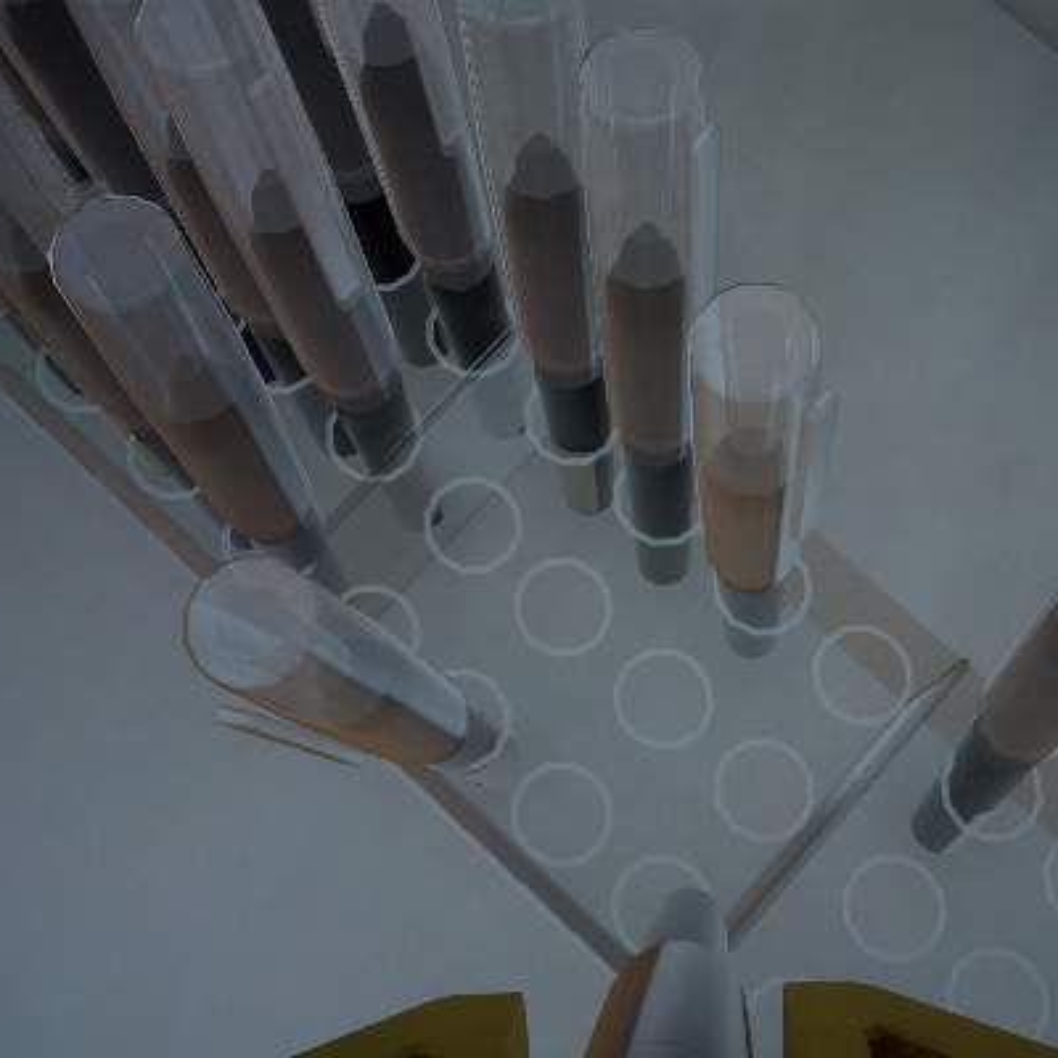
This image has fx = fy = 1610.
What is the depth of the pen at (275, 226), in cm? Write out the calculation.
True size ≈ 1.1 cm
Edges: (236, 245), (340, 195)
Apparent size = sqrt((340 - 236)^2 + (245 - 195)^2) = 115 px
Distance = focal length * true size / apparent size = 1610 * 1.1 / 115 = 15.4 cm
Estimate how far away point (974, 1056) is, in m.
0.078
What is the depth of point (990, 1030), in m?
0.081
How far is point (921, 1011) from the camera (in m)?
0.084
